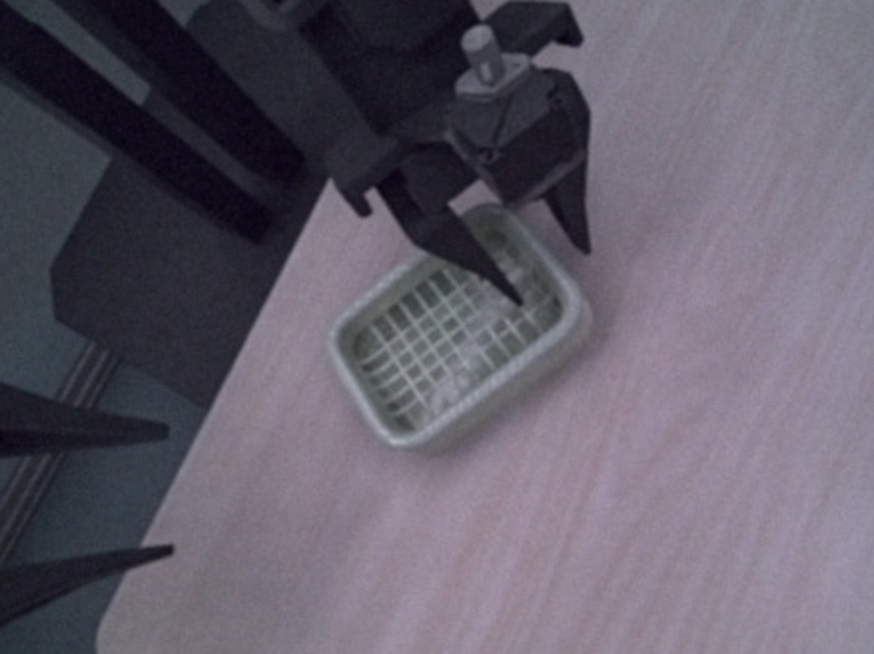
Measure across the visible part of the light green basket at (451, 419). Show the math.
Actual size ≈ 12.0 cm
Edges: (356, 406), (556, 257)
Apparent size = √((556 − 356)² + (406 − 257)²) = 249 px
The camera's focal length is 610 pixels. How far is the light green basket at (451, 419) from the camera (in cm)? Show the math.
Distance from the camera = focal length × actual size / apparent size = 610 × 12.0 / 249 = 29.4 cm
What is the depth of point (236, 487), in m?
0.348
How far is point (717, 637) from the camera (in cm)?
26.5
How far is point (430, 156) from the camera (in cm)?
21.5
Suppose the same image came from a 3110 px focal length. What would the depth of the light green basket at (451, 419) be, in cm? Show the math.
Distance from the camera = focal length × actual size / apparent size = 3110 × 12.0 / 249 = 149.9 cm
